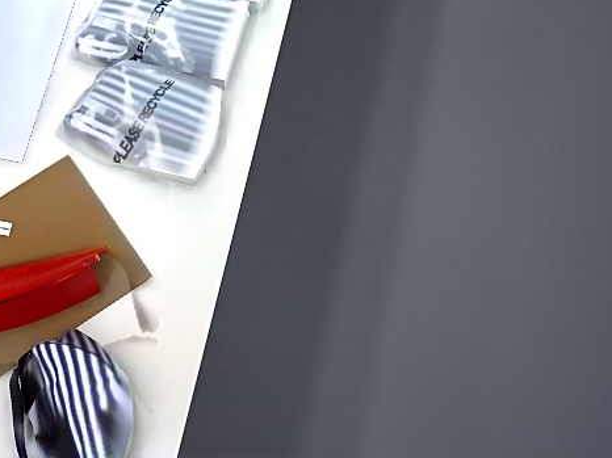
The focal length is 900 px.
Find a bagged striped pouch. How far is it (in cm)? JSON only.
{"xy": [179, 21], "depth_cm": 206.5}
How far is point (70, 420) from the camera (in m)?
1.801
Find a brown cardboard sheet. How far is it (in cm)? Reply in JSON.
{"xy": [63, 218], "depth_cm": 200.4}
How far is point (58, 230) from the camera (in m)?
1.995
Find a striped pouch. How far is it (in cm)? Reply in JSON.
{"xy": [92, 423], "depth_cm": 179.0}
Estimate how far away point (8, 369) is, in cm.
189.8
